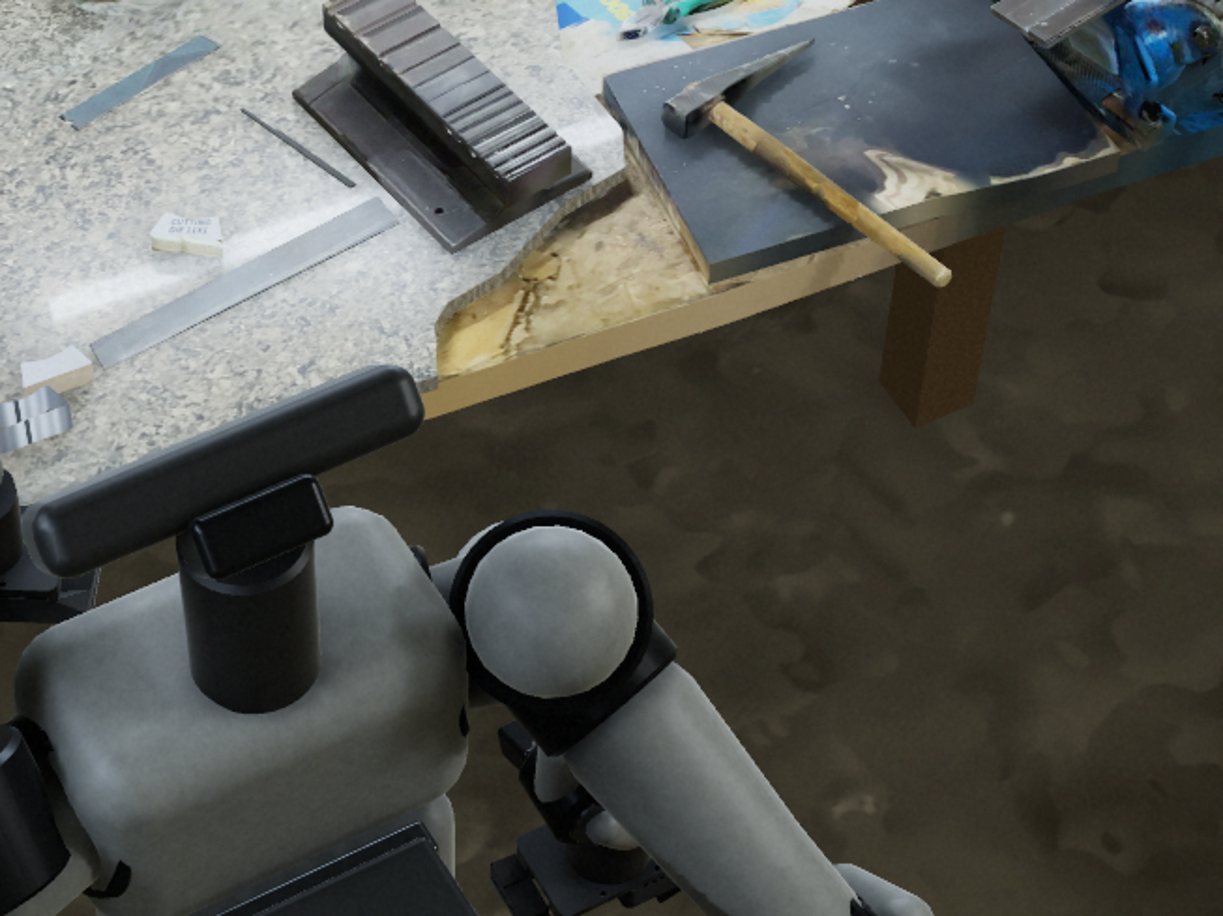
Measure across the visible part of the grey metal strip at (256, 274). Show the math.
Physical size: about 23.5 cm
Endpoints: (95, 356), (388, 209)
Size in the image = sqrt((388 - 95)^2 + (356 - 209)^2) = 328 px
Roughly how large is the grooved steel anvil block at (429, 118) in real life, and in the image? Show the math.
Physical size: about 21.2 cm
Endpoints: (322, 14), (526, 214)
Size in the image = sqrt((526 - 322)^2 + (214 - 14)^2) = 286 px
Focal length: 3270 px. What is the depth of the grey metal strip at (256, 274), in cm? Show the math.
Depth = focal length * physical size / size in the image = 3270 * 23.5 / 328 = 234.3 cm
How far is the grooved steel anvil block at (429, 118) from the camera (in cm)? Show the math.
Depth = focal length * physical size / size in the image = 3270 * 21.2 / 286 = 242.4 cm
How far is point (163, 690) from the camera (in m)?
1.474
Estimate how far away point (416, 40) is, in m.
2.302
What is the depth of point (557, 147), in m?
2.237
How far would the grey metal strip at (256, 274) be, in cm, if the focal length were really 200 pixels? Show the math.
Depth = focal length * physical size / size in the image = 200 * 23.5 / 328 = 14.3 cm
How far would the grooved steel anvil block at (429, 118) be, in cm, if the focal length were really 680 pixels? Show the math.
Depth = focal length * physical size / size in the image = 680 * 21.2 / 286 = 50.4 cm
